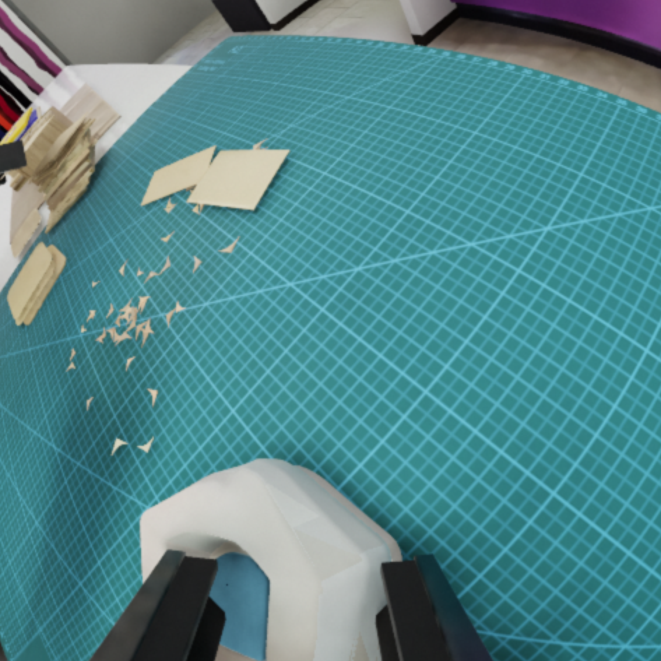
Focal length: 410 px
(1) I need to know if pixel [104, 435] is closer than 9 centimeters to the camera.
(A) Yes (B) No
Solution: (B) No
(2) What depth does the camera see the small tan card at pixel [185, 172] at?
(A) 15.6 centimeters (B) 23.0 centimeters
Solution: (B) 23.0 centimeters
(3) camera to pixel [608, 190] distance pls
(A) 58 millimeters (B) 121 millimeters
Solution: (B) 121 millimeters
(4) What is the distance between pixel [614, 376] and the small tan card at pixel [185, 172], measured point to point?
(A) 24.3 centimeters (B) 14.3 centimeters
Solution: (A) 24.3 centimeters
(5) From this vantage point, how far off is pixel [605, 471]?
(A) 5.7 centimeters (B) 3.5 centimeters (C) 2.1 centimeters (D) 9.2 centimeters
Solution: (D) 9.2 centimeters
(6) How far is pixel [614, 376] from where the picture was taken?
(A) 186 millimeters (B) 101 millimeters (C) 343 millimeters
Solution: (B) 101 millimeters
